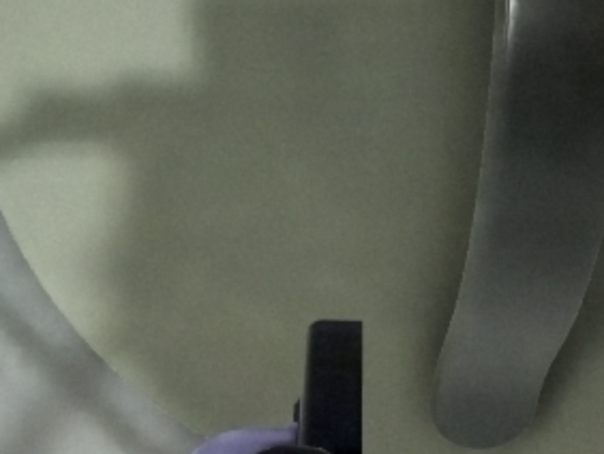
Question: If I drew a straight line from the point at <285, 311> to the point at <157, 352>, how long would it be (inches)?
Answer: Approximately 1.1 inches.

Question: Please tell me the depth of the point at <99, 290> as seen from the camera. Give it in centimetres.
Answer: Approximately 24.6 centimetres.

